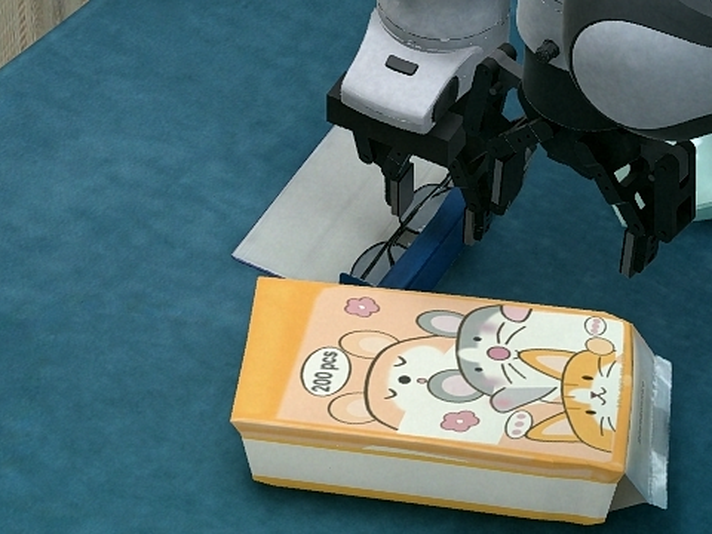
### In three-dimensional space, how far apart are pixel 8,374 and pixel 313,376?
0.23 metres

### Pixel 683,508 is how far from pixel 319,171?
0.39 metres

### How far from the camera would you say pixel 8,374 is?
2.22 metres

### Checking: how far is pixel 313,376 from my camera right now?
2.13 metres

